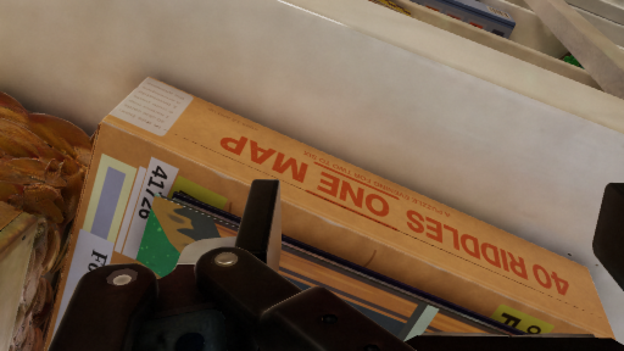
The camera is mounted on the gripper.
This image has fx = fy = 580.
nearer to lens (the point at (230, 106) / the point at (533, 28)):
point at (230, 106)
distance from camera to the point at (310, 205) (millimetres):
254
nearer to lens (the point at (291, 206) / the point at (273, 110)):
point at (291, 206)
